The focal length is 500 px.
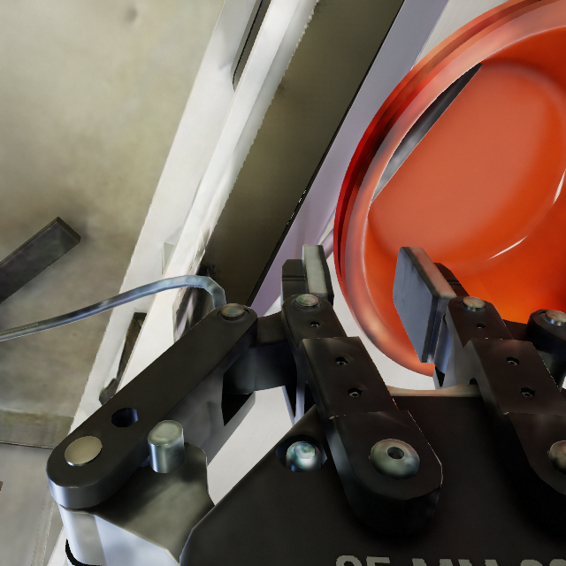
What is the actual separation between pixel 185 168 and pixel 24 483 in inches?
36.39

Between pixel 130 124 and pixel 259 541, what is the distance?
1128mm

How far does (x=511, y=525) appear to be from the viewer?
0.071 metres

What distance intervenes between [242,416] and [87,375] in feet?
4.669

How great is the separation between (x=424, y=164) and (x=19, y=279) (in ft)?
3.679

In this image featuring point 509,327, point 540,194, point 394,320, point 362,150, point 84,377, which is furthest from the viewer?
point 84,377

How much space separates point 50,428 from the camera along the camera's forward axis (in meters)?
1.424

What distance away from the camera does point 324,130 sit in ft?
1.289

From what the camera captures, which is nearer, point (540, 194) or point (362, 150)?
point (362, 150)

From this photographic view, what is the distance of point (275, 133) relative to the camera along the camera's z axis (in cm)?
50.0

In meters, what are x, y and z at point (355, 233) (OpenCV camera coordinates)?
(0.026, -0.018, 0.175)

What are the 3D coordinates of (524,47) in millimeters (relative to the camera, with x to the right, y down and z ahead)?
(91, -89, 189)

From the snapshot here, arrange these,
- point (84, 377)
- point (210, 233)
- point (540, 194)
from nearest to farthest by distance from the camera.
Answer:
1. point (540, 194)
2. point (210, 233)
3. point (84, 377)

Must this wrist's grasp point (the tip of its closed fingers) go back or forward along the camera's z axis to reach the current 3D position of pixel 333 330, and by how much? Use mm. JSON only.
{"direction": "back", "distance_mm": 57}

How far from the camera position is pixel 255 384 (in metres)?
0.121

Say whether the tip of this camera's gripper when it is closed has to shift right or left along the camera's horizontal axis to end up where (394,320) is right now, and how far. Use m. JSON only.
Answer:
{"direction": "right", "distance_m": 0.024}

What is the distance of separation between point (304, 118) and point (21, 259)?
2.955 ft

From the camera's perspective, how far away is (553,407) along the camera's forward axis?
8.5cm

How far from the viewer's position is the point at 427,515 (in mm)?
68

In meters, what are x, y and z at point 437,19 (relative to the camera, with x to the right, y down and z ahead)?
(0.063, -0.108, 0.204)

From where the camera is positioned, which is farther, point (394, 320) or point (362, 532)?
point (394, 320)

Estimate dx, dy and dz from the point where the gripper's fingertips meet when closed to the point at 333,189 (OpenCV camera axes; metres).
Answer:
(0.000, -0.042, 0.079)

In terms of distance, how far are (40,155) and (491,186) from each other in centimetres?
106.7

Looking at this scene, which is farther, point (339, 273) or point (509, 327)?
point (339, 273)

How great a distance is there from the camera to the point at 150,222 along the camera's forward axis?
1.069m

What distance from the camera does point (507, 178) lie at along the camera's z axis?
0.237 m

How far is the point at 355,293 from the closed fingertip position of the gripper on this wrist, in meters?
0.021
